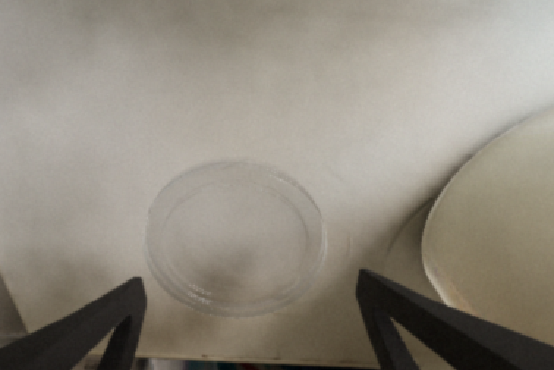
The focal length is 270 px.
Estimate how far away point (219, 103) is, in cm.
15.4
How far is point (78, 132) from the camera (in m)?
0.16
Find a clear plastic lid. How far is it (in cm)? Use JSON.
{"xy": [224, 226], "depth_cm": 17.5}
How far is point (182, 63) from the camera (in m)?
0.14
